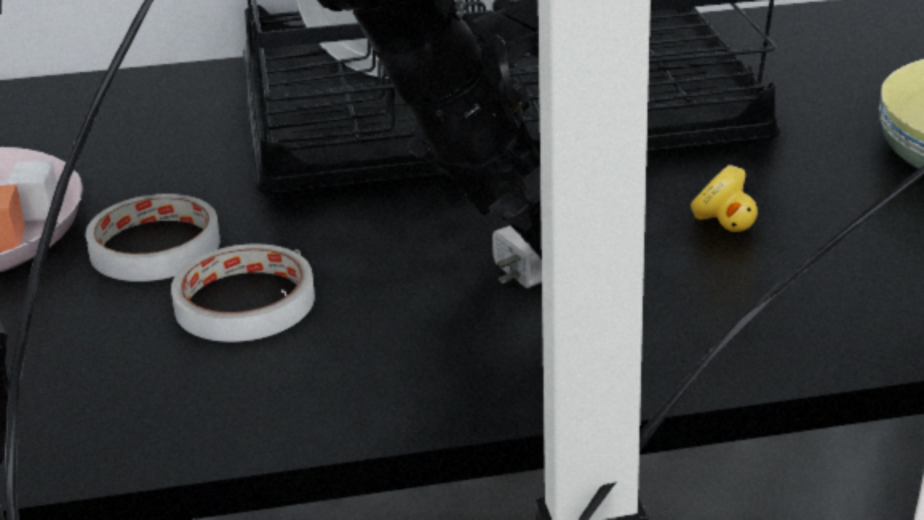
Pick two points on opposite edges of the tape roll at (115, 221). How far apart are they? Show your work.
Actual size ≈ 8.9 cm
Edges: (88, 246), (218, 228)
Size in pixels = sqrt((218 - 88)^2 + (246 - 228)^2) = 131 px
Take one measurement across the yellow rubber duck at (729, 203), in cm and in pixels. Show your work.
Actual size ≈ 4.1 cm
Edges: (709, 184), (751, 225)
Size in pixels = sqrt((751 - 709)^2 + (225 - 184)^2) = 59 px
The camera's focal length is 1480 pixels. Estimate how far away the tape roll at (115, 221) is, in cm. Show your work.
Depth = focal length * actual size / size in pixels = 1480 * 8.9 / 131 = 100.5 cm
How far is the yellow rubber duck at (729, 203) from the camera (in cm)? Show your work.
Depth = focal length * actual size / size in pixels = 1480 * 4.1 / 59 = 102.8 cm
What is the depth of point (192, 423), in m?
0.868
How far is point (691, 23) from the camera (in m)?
1.356
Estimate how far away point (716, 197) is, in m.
1.031
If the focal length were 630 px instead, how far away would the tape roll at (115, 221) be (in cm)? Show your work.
Depth = focal length * actual size / size in pixels = 630 * 8.9 / 131 = 42.8 cm
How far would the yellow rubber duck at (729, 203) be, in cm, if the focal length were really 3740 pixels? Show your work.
Depth = focal length * actual size / size in pixels = 3740 * 4.1 / 59 = 259.9 cm
